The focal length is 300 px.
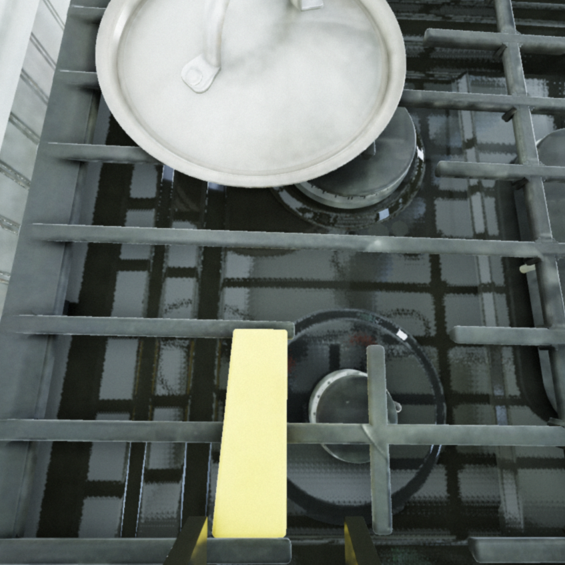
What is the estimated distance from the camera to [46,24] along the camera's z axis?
11.64 inches

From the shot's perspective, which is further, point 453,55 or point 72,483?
point 453,55

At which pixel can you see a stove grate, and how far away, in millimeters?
(48,249), 169 millimeters

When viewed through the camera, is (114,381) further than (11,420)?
Yes

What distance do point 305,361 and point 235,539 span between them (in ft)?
0.343

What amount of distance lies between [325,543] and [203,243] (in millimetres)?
205

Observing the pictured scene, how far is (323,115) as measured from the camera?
18.3 cm

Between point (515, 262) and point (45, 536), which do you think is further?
point (515, 262)

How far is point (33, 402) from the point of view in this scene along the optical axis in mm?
153

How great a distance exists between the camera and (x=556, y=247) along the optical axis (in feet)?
0.578

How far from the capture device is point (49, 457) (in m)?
0.174

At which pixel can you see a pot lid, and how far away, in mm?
(267, 39), 180 mm

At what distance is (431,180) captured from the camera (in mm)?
253

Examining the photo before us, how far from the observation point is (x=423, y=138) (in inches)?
10.29

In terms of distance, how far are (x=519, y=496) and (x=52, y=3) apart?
575mm

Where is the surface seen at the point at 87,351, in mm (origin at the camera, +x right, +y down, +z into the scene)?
(-120, 42, 187)

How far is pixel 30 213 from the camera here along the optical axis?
6.73 inches

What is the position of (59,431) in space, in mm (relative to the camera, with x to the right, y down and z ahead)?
(-107, 72, 146)

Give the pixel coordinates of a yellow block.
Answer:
[265, 483]

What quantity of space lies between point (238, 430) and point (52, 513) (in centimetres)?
13.5
